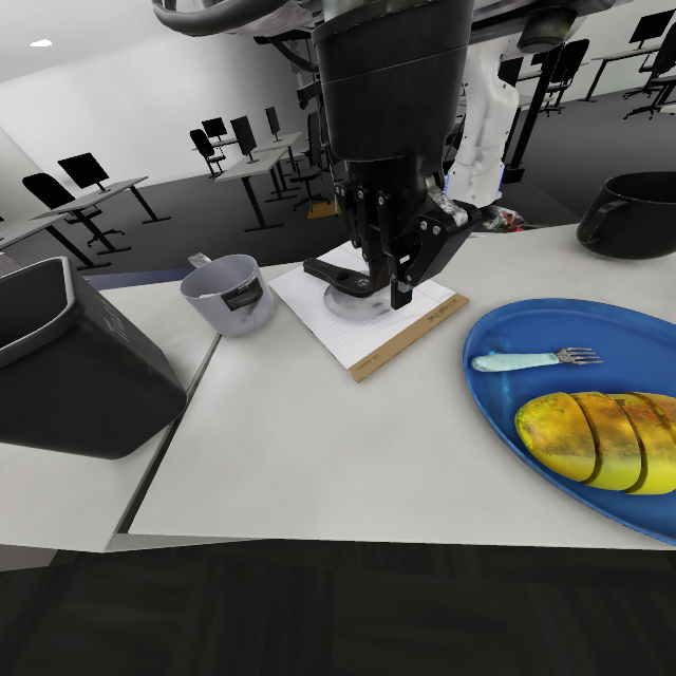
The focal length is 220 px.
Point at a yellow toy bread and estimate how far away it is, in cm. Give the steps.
Pixel: (569, 432)
Opposite edges: (595, 392), (595, 487)
Apparent size = 487 − 392 = 95 px
Real size ≈ 7.9 cm
Depth = focal length × real size / apparent size = 220 × 7.9 / 95 = 18.3 cm
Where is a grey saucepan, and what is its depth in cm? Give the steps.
Pixel: (247, 311)
Opposite edges: (193, 306), (261, 275)
Apparent size = √((261 − 193)² + (306 − 275)²) = 75 px
Real size ≈ 10.8 cm
Depth = focal length × real size / apparent size = 220 × 10.8 / 75 = 31.7 cm
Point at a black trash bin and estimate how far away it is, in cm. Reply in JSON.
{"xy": [69, 338], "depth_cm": 17.5}
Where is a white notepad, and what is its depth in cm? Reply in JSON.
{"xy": [430, 301], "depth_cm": 34.0}
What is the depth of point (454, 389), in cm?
25.2
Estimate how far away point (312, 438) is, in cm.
24.1
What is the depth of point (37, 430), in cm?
18.6
